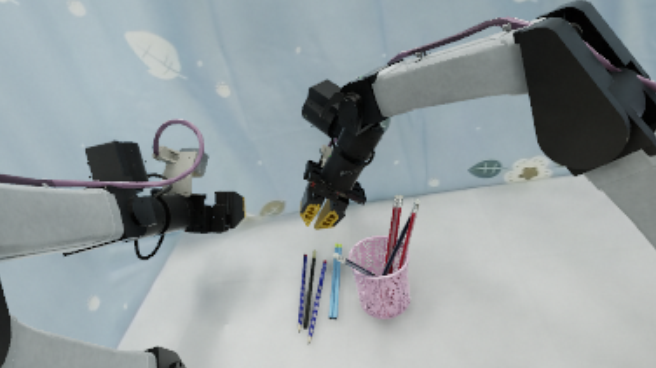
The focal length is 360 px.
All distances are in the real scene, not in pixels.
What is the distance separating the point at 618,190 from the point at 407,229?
0.814 ft

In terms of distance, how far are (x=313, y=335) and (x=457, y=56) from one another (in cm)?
42.2

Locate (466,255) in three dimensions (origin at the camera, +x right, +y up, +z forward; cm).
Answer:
(23.7, -12.4, 61.3)

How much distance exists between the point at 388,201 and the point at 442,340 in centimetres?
34.5

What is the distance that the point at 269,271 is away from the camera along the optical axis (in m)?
0.668

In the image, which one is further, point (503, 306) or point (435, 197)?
point (435, 197)

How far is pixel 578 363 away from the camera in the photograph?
17.07 inches

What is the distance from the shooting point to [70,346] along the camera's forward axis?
0.869 feet

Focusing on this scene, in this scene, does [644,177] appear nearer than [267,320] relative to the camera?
Yes

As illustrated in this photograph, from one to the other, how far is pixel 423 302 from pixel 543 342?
0.528 ft

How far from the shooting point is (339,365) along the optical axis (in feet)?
1.595

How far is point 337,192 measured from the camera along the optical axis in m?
0.554

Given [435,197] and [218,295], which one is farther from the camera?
[435,197]

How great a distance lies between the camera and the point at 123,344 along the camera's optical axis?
0.584m

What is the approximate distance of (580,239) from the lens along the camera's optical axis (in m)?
0.597

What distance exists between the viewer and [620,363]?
16.74 inches

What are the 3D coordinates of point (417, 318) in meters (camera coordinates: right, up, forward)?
(0.133, -0.200, 0.527)
